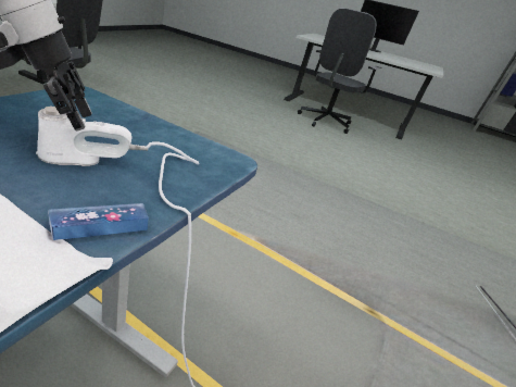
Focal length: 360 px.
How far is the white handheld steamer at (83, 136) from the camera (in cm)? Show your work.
True span ≈ 18.6 cm
Endpoints: (38, 134), (131, 139)
Apparent span = √((131 - 38)² + (139 - 134)²) = 93 px
Depth = focal length · true span / apparent span = 360 · 18.6 / 93 = 72.0 cm
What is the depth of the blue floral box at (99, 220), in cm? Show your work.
True span ≈ 15.6 cm
Endpoints: (50, 224), (148, 218)
Apparent span = √((148 - 50)² + (224 - 218)²) = 98 px
Depth = focal length · true span / apparent span = 360 · 15.6 / 98 = 57.3 cm
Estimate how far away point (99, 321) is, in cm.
137.2
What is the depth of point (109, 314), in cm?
131.6
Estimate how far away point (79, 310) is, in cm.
140.9
